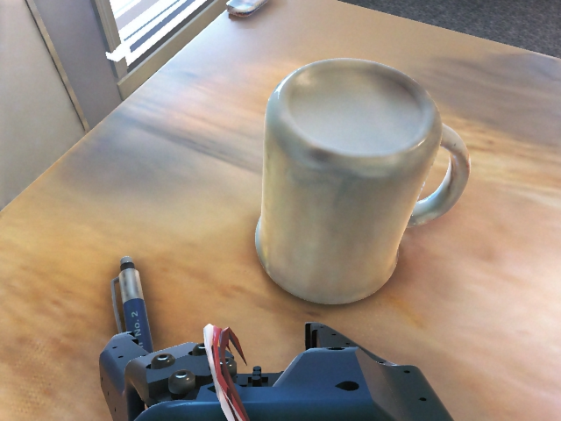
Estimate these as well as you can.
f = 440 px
sideways offset the mechanical pencil at (137,301) vs gripper
A rough figure will do.
Answer:
6 cm left
How far away from the fingertips is the surface at (286,361)? A rough figure will do.
Answer:
4 cm
Determine which is closer to the fingertips between the surface at (42,353) and the surface at (386,314).
Answer:
the surface at (386,314)
Give the along-axis distance from the fingertip plane to the mechanical pencil at (137,301). A rough figure will do.
Answer:
3 cm
